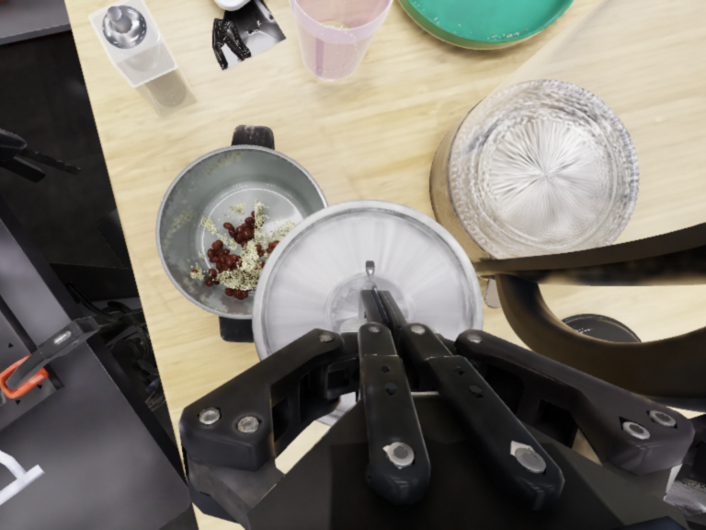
[INFO] distance, fingertips to the small clear jar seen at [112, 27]: 0.240 m.
